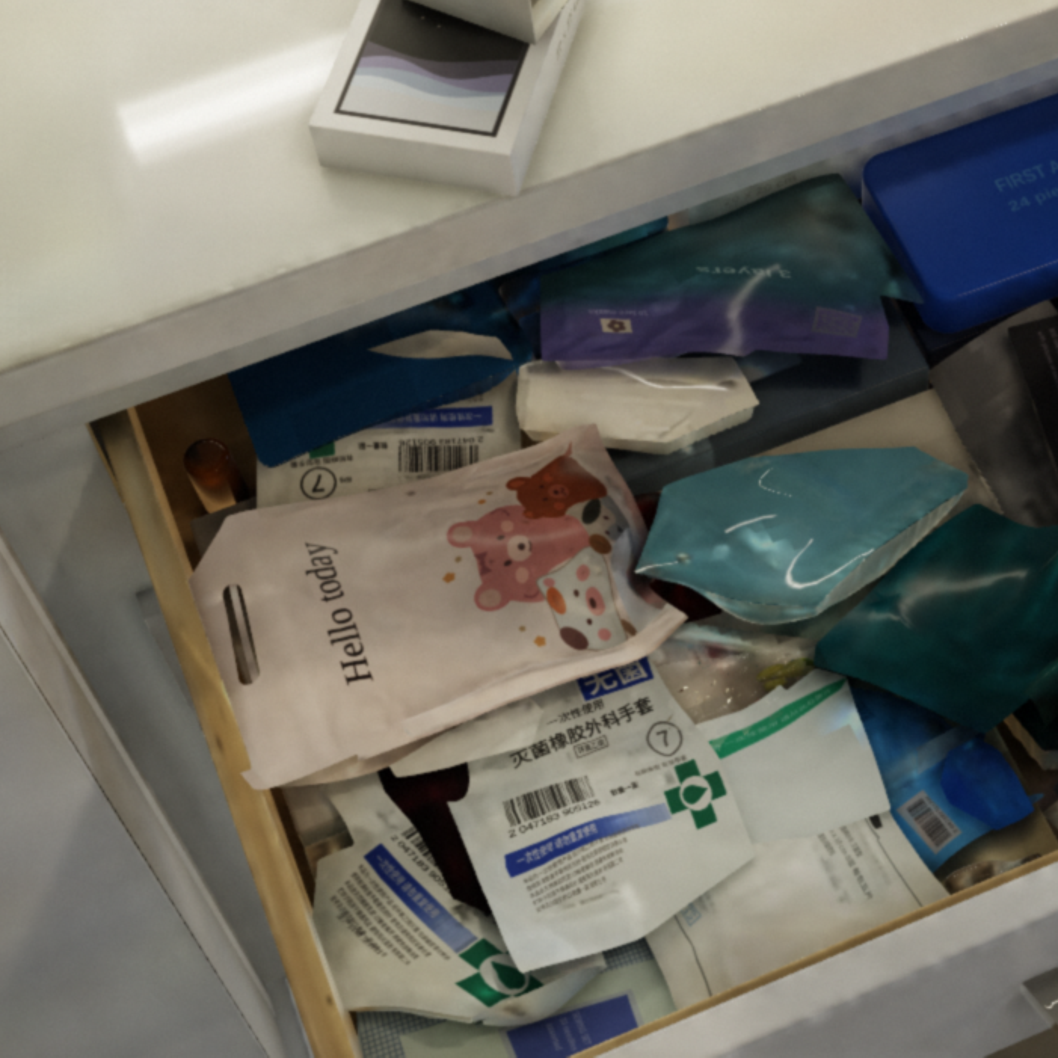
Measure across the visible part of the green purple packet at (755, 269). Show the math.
Real size ≈ 18.7 cm
Opposite edges: (540, 277), (901, 264)
Size in pixels = √((901 - 540)² + (277 - 264)²) = 361 px
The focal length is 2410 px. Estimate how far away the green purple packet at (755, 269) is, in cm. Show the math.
Depth = focal length × real size / size in pixels = 2410 × 18.7 / 361 = 124.8 cm
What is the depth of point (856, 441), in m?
1.233
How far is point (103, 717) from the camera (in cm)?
133.5
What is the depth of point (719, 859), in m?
1.089
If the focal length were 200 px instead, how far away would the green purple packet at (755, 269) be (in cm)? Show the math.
Depth = focal length × real size / size in pixels = 200 × 18.7 / 361 = 10.4 cm
